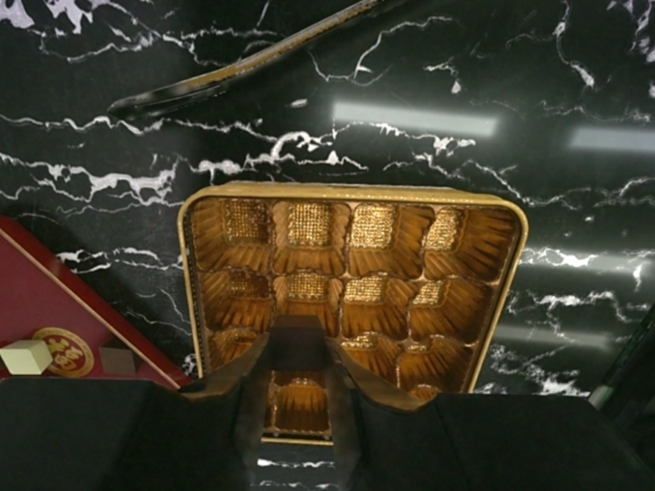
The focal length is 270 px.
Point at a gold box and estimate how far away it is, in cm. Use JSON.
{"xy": [335, 192], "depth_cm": 13.6}
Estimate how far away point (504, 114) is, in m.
0.169
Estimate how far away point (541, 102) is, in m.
0.166
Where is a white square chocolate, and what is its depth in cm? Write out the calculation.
Pixel: (36, 353)
Edges: (25, 340), (25, 374)
Size in the image = 374 − 340 = 34 px
Real size ≈ 2.9 cm
Depth = focal length × real size / size in the image = 270 × 2.9 / 34 = 23.0 cm
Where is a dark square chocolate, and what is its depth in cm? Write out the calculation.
Pixel: (293, 336)
Edges: (297, 314), (297, 371)
Size in the image = 371 − 314 = 57 px
Real size ≈ 3.0 cm
Depth = focal length × real size / size in the image = 270 × 3.0 / 57 = 14.2 cm
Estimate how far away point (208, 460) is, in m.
0.057
